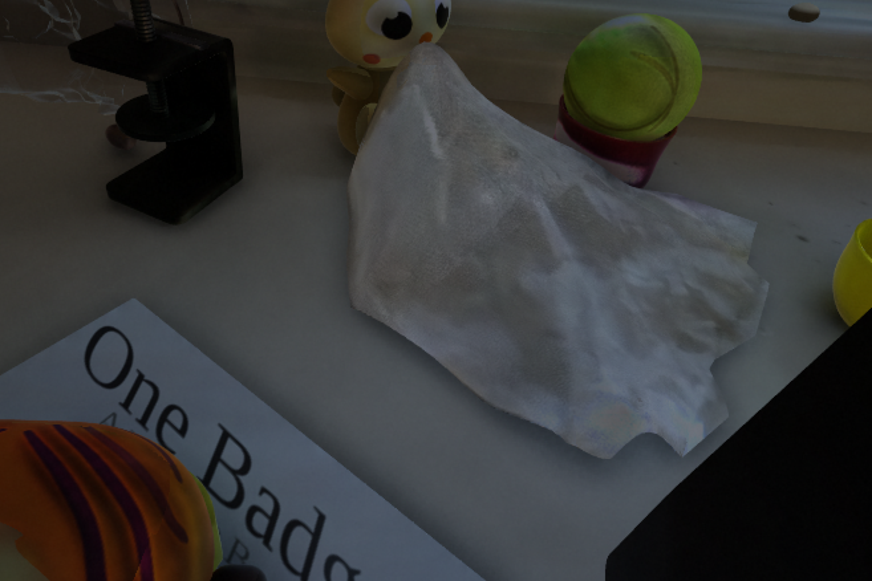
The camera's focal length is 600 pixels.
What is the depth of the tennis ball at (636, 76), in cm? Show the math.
True size ≈ 5.9 cm
Endpoints: (572, 55), (696, 96)
Size in pixels = √((696 − 572)² + (96 − 55)²) = 131 px
Distance = focal length × true size ÷ size in pixels = 600 × 5.9 ÷ 131 = 27.0 cm
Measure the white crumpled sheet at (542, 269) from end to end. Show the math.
True size ≈ 17.1 cm
Endpoints: (353, 164), (711, 363)
Size in pixels = √((711 − 353)² + (363 − 164)²) = 410 px
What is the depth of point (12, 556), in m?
0.092
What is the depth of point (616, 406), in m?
0.185
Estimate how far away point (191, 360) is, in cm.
19.9
